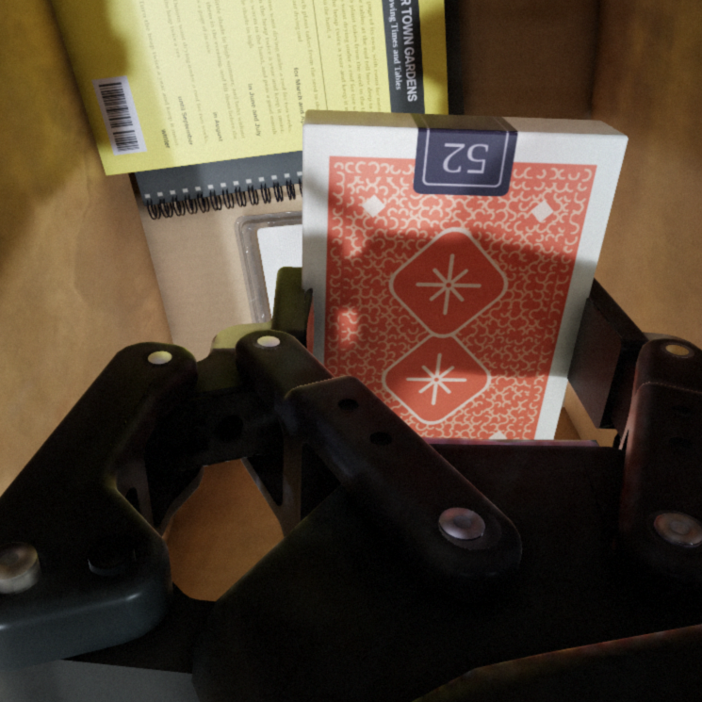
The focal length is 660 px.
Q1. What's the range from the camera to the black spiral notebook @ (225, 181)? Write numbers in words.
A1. four hundred thirty-four millimetres

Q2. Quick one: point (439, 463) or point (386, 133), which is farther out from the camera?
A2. point (386, 133)

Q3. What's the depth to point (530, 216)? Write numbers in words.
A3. one hundred forty millimetres

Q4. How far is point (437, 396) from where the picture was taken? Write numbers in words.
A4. one hundred sixty-three millimetres

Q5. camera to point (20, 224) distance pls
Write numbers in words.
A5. two hundred ninety-six millimetres

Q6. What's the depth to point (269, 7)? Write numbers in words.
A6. three hundred fifty-seven millimetres

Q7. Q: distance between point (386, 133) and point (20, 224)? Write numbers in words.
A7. two hundred twenty-seven millimetres

